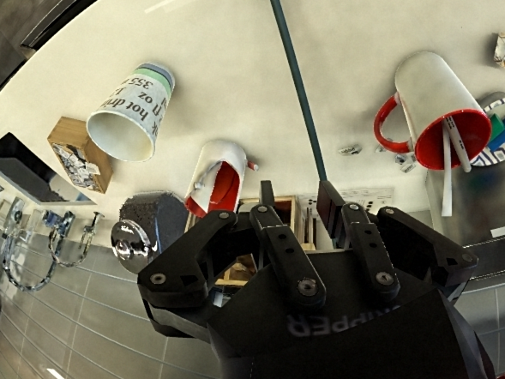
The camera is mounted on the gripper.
To aim at the white stick, where should the TCP go, across and up or down? Roughly is fine. Write numbers in words.
=> nineteen centimetres to the right and four centimetres up
tcp to the white stick along the approach axis, how far
Roughly is fine. Write numbers in words.
=> six centimetres
Need to align with the paper cup at pixel 116,130: what's my horizontal and vertical correction? Roughly is fine. Write numbers in words.
=> twenty centimetres to the left and two centimetres up
how far till the fingertips are even with the paper cup at pixel 116,130
Roughly is fine. Write numbers in words.
=> fifteen centimetres
Along the viewing direction, how far away is the spot at pixel 448,125? Roughly is fine. Write numbers in words.
=> twenty-two centimetres
